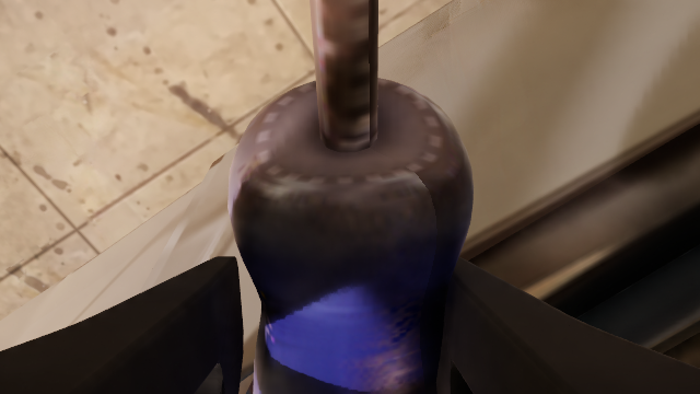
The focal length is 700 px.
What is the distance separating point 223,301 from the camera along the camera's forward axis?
79 millimetres

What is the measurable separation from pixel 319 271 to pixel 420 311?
1.6 cm

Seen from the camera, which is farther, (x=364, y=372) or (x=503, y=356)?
(x=364, y=372)

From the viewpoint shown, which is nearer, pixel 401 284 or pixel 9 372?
pixel 9 372

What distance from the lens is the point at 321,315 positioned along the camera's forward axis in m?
0.075

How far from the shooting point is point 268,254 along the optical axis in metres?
0.067

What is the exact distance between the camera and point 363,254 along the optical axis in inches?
2.56

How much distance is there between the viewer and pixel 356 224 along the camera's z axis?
62 millimetres

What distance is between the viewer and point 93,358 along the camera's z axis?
4.7 cm

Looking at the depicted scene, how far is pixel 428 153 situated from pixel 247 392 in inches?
10.14

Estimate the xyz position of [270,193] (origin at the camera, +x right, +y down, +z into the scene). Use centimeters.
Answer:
(-0.7, 0.0, 6.2)

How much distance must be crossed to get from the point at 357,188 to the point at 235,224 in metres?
0.013

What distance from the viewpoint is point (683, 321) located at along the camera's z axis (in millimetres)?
249

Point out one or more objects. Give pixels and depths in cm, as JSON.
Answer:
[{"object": "blue handled screwdriver", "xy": [329, 211], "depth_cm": 6.2}]

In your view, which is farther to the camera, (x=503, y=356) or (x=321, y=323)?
(x=321, y=323)

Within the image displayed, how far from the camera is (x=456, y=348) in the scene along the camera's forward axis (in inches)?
2.92

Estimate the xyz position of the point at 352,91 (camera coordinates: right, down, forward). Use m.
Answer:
(0.000, -0.008, 0.056)
